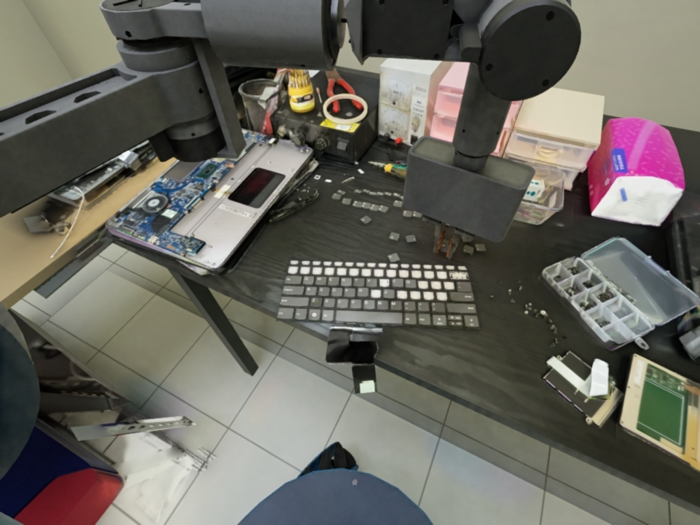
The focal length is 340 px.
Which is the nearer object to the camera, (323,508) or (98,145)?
(98,145)

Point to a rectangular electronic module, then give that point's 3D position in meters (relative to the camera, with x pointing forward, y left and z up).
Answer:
(599, 402), at (0.391, -0.287, -0.162)

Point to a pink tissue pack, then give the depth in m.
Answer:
[634, 190], 0.527 m

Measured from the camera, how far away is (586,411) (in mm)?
386

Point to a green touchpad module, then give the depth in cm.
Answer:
(649,405), 38.6 cm

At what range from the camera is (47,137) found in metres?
0.251

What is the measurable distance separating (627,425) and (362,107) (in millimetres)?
641

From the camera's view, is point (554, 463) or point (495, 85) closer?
point (495, 85)

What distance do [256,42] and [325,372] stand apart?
42.27 inches

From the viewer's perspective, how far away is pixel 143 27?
27.2cm

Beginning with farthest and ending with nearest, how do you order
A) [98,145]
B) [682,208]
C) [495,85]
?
1. [682,208]
2. [98,145]
3. [495,85]

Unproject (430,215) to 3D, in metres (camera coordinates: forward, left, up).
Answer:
(0.445, -0.105, 0.061)

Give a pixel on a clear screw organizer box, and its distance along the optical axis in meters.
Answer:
(637, 314), 0.447 meters

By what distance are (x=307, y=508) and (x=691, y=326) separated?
75.0 centimetres

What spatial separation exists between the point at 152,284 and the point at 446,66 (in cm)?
136.9

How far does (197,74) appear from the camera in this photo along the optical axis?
31.2 cm

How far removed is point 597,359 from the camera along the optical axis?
40.3 cm

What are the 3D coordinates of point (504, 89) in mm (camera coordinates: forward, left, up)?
(238, -108, 121)

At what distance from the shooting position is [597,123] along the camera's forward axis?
1.915ft

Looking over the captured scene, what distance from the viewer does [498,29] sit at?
21.1 centimetres

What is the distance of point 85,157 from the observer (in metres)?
0.277
